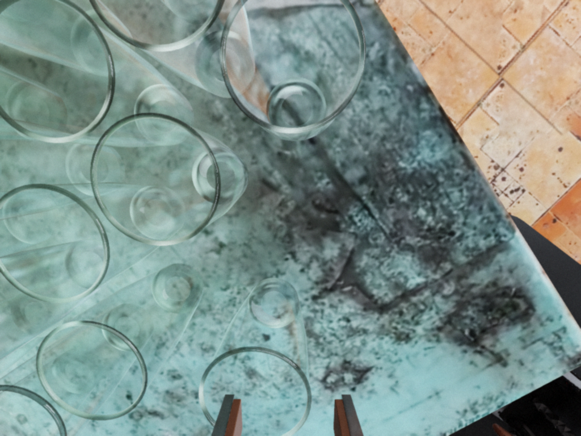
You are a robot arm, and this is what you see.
Of the two, the spot at pixel x=564, y=390 and the clear glass container at x=140, y=149, the one nearest the camera is the clear glass container at x=140, y=149.
The estimated distance from the clear glass container at x=140, y=149 to the spot at pixel x=238, y=416 is 14.0 cm.
Checking the spot at pixel x=571, y=426 against the spot at pixel x=238, y=416, the farther from the camera turns out to be the spot at pixel x=571, y=426.
